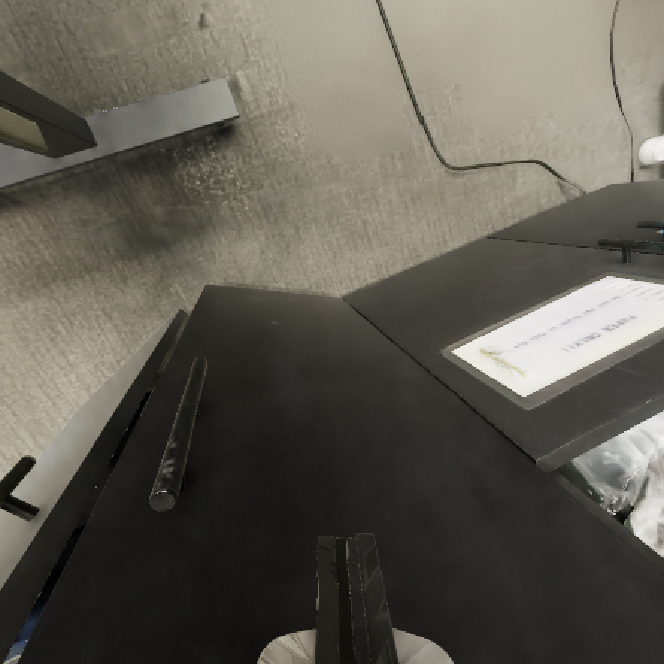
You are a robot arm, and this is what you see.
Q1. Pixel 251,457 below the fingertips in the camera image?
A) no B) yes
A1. A

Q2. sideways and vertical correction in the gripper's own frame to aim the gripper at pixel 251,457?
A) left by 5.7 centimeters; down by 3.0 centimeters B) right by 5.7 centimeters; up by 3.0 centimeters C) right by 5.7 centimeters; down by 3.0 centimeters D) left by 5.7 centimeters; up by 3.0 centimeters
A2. A

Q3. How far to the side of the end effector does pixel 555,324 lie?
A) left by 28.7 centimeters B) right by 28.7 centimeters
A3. B

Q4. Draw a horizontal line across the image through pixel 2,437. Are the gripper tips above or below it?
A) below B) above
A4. A

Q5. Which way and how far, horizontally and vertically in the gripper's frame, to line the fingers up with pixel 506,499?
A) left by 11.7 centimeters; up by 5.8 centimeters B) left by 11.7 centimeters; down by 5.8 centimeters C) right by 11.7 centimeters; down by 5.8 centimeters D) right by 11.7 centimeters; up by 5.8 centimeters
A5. C

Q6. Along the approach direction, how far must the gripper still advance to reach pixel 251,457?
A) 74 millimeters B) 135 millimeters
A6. B

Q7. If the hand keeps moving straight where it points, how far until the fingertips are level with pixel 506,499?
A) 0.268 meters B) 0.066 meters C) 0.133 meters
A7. C

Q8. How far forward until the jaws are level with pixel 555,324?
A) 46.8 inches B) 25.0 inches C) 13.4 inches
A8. C

